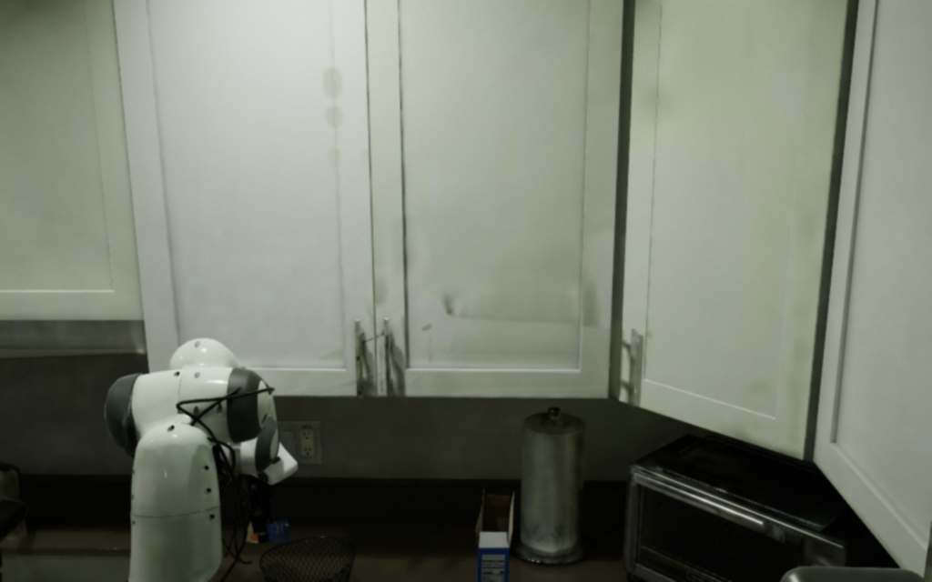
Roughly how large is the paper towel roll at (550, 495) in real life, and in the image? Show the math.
Actual size ≈ 29.9 cm
Edges: (549, 556), (553, 426)
Size in the image = sqrt((553 - 549)^2 + (556 - 426)^2) = 130 px
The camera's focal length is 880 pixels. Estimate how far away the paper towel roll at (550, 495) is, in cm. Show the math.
Distance from the camera = focal length * actual size / size in the image = 880 * 29.9 / 130 = 202.4 cm
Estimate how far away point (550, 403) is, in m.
2.062
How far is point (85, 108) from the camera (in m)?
1.620
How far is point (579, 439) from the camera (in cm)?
190.4
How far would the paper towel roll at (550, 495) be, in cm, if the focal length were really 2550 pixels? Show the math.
Distance from the camera = focal length * actual size / size in the image = 2550 * 29.9 / 130 = 586.5 cm
